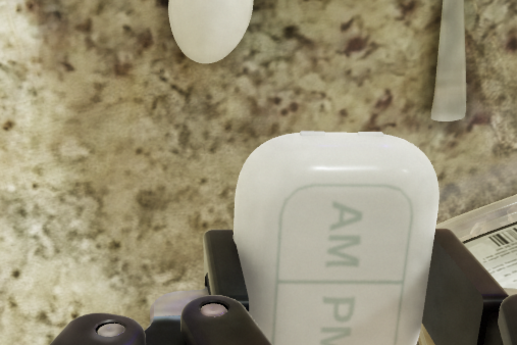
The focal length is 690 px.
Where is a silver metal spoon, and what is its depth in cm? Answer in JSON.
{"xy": [453, 37], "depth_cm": 30.8}
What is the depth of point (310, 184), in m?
0.142
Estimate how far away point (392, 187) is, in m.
0.142
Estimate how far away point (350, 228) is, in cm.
14.5
